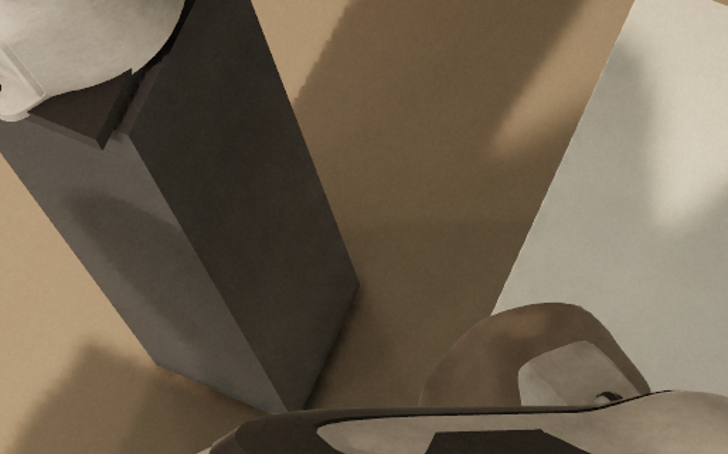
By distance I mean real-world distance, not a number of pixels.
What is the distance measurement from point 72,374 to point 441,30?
46.6 centimetres

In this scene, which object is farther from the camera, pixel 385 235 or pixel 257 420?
pixel 385 235

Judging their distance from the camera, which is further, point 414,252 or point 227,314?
point 414,252

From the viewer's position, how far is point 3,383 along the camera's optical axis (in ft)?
7.416

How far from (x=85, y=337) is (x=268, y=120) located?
55.5 cm

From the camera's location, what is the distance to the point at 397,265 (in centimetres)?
225.5

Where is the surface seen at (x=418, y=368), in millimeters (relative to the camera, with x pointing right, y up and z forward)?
(49, -126, 2223)

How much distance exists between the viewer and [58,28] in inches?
56.43

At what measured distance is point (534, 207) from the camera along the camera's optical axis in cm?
225.8

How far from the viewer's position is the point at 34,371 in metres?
2.261

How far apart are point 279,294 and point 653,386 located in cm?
61.8

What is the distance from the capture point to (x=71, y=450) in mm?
2234

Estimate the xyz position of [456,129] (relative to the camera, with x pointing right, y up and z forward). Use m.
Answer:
(0.085, 0.090, 2.289)

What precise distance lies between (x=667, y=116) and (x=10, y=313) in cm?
96.7

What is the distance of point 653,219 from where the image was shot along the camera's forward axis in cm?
144.9

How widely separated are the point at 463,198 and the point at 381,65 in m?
0.153

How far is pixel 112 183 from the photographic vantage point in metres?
1.642

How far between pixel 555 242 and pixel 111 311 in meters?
0.891

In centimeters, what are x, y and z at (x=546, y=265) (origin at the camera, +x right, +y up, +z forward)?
(10.6, -2.2, 144.8)

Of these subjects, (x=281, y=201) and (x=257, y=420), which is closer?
(x=257, y=420)

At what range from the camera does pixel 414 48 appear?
2318 millimetres

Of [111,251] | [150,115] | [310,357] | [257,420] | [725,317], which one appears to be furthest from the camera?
[310,357]

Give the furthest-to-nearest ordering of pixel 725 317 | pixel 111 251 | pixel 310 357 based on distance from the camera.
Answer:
pixel 310 357, pixel 111 251, pixel 725 317
